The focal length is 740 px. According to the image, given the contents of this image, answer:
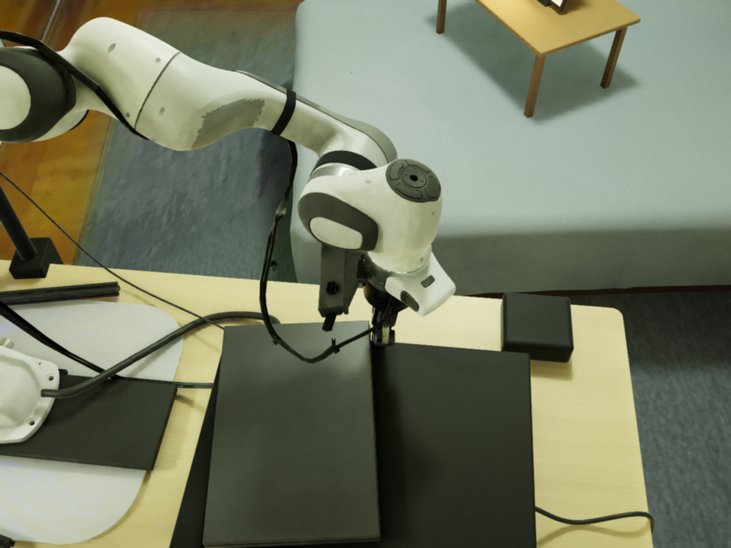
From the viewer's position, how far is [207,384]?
1.18m

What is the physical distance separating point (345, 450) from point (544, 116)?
4.640 feet

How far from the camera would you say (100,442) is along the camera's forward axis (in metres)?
1.13

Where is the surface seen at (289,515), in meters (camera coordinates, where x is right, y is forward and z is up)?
(-0.099, 0.969, -0.317)

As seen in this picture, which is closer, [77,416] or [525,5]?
[77,416]

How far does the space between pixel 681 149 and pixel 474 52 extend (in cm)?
69.7

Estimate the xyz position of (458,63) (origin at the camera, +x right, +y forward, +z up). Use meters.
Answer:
(0.286, 2.277, 0.651)

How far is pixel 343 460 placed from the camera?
1.01 m

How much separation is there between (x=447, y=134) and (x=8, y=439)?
54.25 inches

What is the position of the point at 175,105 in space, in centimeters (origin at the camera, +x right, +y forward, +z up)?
(-21.9, 85.1, 19.4)

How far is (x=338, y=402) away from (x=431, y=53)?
1532 mm

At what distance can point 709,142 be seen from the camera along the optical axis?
2051mm

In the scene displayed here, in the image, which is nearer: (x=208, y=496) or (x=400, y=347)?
(x=208, y=496)

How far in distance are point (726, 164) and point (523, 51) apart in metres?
0.71

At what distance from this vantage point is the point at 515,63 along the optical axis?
89.97 inches

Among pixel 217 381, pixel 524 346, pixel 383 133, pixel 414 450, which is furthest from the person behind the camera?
pixel 524 346

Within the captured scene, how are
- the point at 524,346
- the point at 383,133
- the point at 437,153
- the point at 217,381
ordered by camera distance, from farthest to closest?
the point at 437,153 > the point at 524,346 > the point at 217,381 > the point at 383,133

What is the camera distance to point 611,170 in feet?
6.52

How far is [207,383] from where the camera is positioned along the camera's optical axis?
118.1cm

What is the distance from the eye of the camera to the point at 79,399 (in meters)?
1.18

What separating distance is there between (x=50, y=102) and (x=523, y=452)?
0.76 m

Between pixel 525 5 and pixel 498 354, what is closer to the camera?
pixel 498 354

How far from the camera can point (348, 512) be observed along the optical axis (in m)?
0.97
